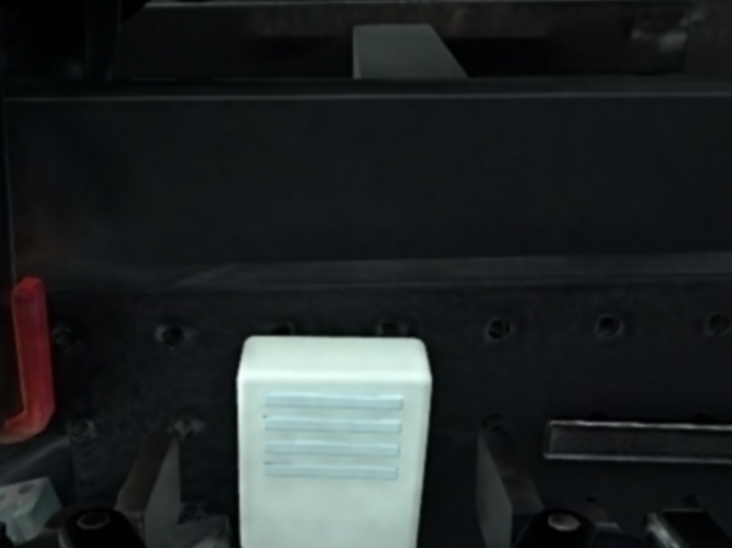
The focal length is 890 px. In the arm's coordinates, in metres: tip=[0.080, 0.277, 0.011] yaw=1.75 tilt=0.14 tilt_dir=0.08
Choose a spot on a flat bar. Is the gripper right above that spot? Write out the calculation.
Flat bar: at (640, 432)
Going straight down, the gripper lands at: (327, 426)
Offset right in the picture ≈ 0.075 m
Offset up in the picture ≈ 0.002 m
Picture right, in the arm's axes = (cos(yaw), sin(yaw)) = (cos(1.75), sin(1.75)) = (-0.178, 0.984)
Picture up, in the arm's axes = (-sin(yaw), cos(yaw)) = (-0.984, -0.178)
Move = offset right × picture right + offset up × picture up = 0.075 × (-0.178, 0.984) + 0.002 × (-0.984, -0.178) = (-0.015, 0.073) m
Goal = tip + move = (0.080, 0.277) + (-0.015, 0.073) = (0.065, 0.350) m
Distance to move = √((-0.015)² + 0.073²) = 0.075 m
Lined up (within 0.02 m)? 0.075 ≥ 0.02, so no
